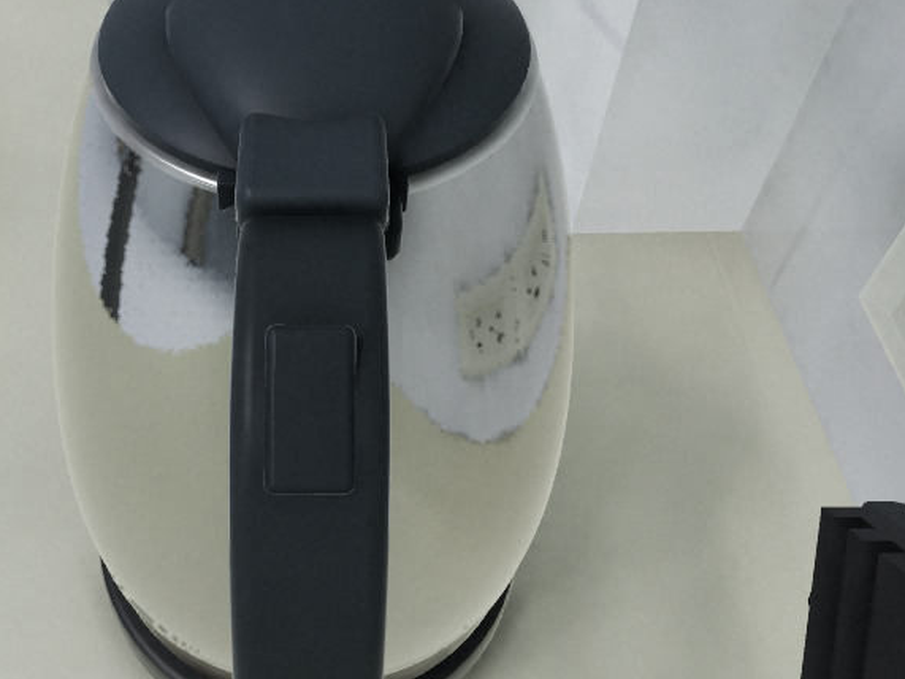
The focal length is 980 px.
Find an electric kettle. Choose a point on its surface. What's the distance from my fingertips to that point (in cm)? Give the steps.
Where the fingertips would meet: pixel (317, 596), depth ≈ 7.9 cm
Electric kettle: pixel (281, 459), depth ≈ 14.9 cm
Ahead = object depth - fingertip depth = 14.9 - 7.9 = 7.0 cm
Right of the fingertips ≈ -0.5 cm
Down from the fingertips ≈ -0.1 cm
Distance = √(ahead² + right² + down²) = √(7.0² + (-0.5)² + (-0.1)²) = 7.0 cm
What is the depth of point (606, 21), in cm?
42.8
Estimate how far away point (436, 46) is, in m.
0.192
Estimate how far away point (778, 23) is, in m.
0.398
